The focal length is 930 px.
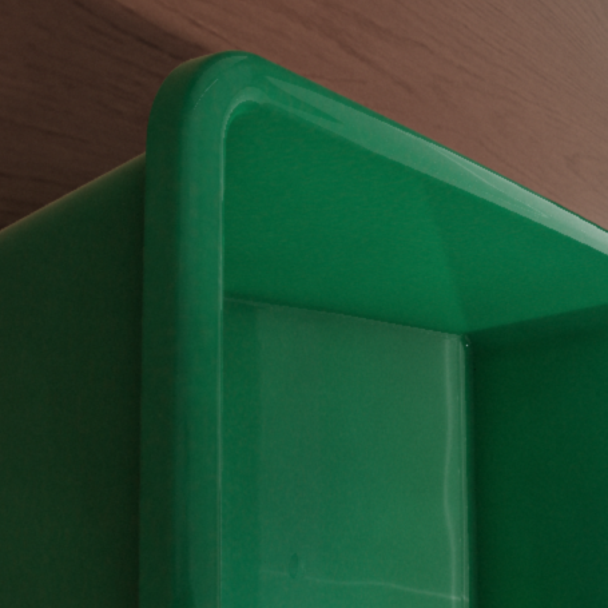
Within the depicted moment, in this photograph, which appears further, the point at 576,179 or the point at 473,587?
the point at 576,179

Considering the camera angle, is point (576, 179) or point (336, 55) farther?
point (576, 179)

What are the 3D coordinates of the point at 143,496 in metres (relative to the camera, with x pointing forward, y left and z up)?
(0.185, 0.032, -0.038)

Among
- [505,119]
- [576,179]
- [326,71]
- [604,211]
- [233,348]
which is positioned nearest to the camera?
[233,348]

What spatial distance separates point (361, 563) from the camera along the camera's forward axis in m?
0.45

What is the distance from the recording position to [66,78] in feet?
1.09

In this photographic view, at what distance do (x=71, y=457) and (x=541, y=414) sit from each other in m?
0.37

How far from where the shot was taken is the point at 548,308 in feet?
1.68

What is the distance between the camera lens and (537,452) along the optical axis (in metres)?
0.54

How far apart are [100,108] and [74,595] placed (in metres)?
0.19

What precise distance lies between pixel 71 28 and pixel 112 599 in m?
0.21

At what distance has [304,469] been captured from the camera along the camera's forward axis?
1.377 ft

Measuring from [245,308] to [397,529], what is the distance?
0.16 meters

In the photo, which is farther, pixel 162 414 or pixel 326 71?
pixel 326 71

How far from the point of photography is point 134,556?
0.21 m

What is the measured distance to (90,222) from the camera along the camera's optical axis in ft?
0.76

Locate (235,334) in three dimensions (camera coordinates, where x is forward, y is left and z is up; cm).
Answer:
(38.9, 2.8, -1.3)

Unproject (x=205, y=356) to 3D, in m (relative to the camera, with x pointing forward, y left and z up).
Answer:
(0.187, 0.020, -0.010)

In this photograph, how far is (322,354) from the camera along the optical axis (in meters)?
0.44

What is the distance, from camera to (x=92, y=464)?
220 millimetres

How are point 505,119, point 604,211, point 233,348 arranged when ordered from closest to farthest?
1. point 233,348
2. point 505,119
3. point 604,211

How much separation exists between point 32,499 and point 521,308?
32.6 cm

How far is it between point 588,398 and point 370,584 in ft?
0.56
